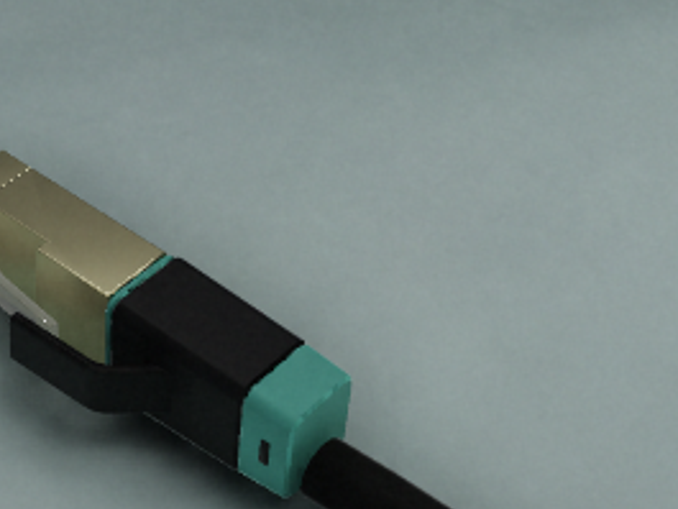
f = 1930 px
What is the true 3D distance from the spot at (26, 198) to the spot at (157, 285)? Close to 1.7 cm.
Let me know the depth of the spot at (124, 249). Around 17.6 cm.
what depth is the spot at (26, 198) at About 18.0 cm.
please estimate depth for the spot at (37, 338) That's 17.2 cm.
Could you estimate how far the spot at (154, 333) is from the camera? Its depth is about 16.9 cm.
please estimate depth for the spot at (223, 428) Roughly 16.9 cm.
